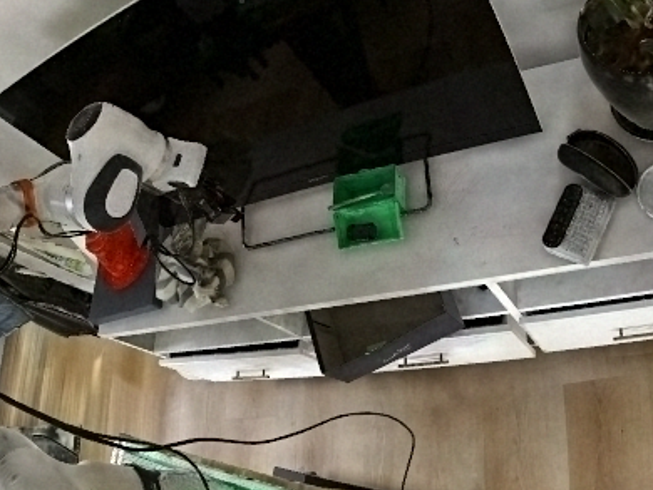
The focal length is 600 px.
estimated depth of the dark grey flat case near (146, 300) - 1.4 metres.
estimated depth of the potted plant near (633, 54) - 0.8 metres.
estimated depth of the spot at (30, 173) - 1.7 metres.
